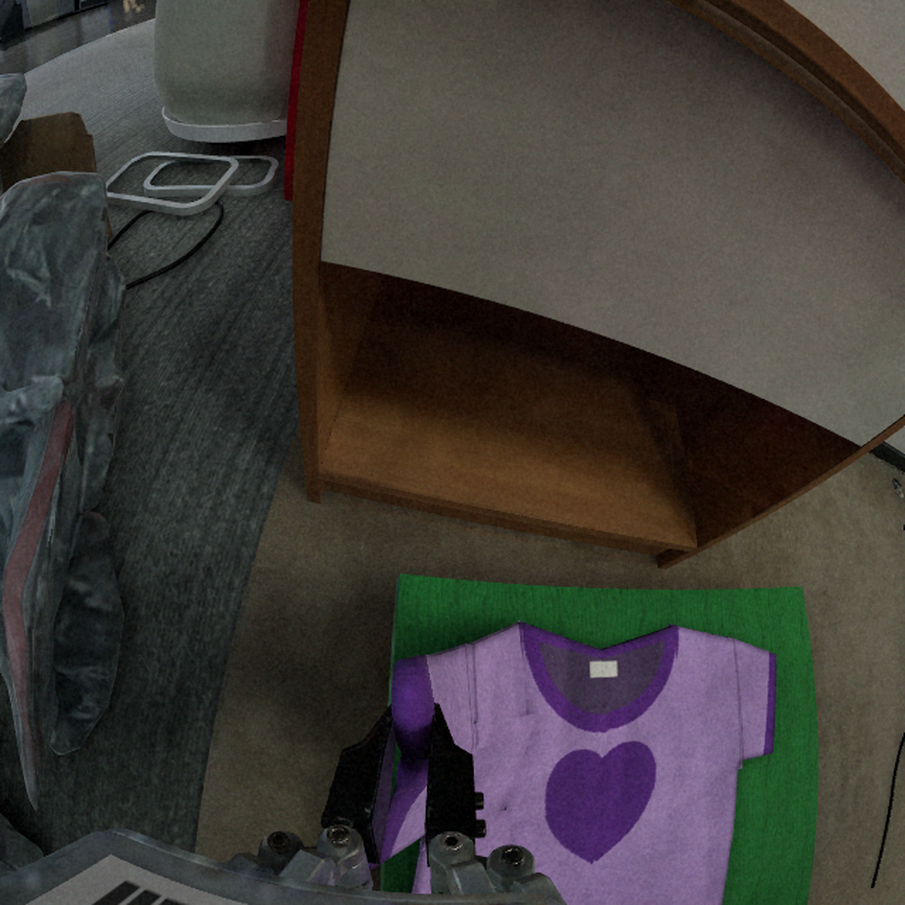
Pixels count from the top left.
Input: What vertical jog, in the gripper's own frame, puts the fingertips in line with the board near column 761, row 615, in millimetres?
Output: Go 109 mm down.
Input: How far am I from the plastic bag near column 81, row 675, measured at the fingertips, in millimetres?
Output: Around 322 mm to the plastic bag near column 81, row 675.
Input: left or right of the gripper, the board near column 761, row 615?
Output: Right, judging by the image.
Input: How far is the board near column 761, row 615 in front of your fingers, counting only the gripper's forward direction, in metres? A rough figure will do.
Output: Around 0.22 m forward.
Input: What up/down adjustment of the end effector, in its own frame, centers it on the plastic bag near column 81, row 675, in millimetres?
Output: It's 106 mm down in the gripper's frame.
